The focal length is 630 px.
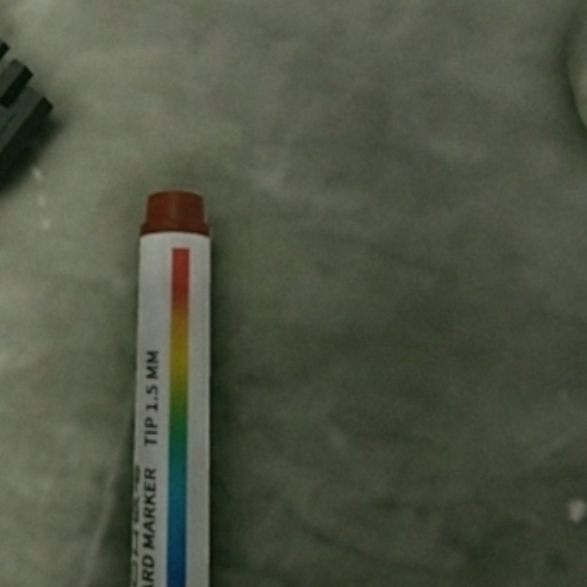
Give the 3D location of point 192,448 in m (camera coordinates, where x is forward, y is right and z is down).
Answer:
(0.085, -0.014, 0.020)

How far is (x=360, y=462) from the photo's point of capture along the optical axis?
9.8cm

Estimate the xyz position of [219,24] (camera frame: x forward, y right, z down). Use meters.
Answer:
(0.102, -0.013, -0.046)

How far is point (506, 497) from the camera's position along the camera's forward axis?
0.102m

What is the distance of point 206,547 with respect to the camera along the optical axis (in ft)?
0.282

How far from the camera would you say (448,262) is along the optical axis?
0.104m

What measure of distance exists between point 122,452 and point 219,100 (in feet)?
0.188

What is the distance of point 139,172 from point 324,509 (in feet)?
0.190

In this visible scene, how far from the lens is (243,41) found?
10.2 centimetres

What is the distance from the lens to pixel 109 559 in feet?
0.297

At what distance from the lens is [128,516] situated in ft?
0.300

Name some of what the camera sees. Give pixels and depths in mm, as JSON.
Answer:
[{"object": "white whiteboard marker", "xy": [170, 370], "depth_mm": 84}]

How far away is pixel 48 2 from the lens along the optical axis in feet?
0.318
